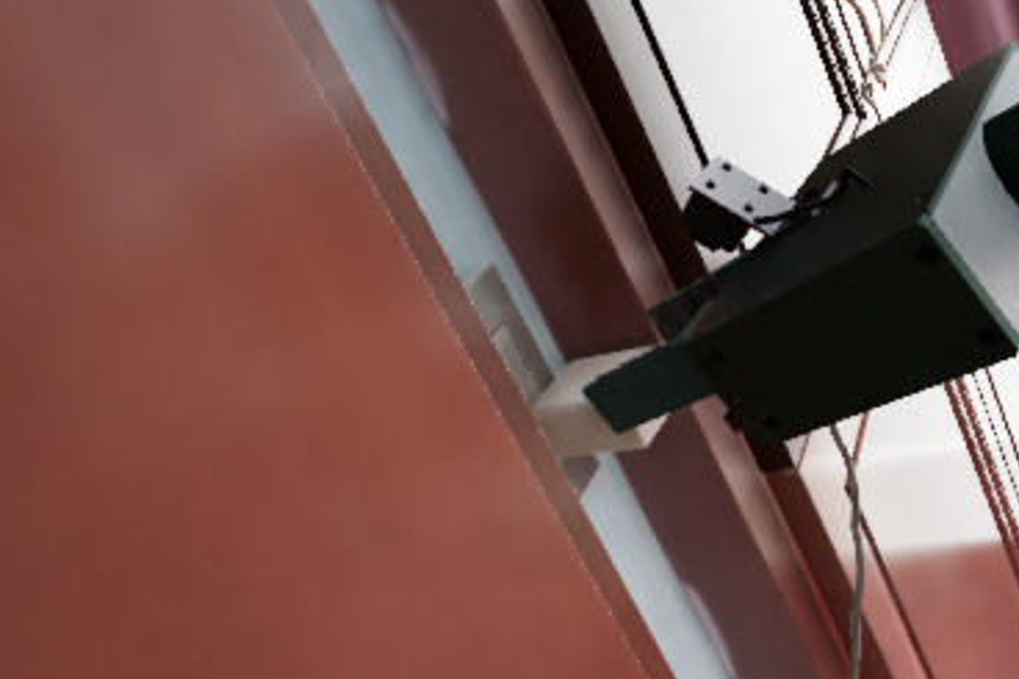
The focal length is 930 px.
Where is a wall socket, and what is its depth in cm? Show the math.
Location: (494, 297)
Endpoints: (476, 269), (542, 393)
Size in the image = sqrt((542 - 476)^2 + (393 - 269)^2) = 140 px
Actual size: about 6.7 cm
Depth = focal length * actual size / size in the image = 930 * 6.7 / 140 = 44.5 cm
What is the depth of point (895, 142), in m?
0.33
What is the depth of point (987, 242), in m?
0.25
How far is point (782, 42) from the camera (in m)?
0.68
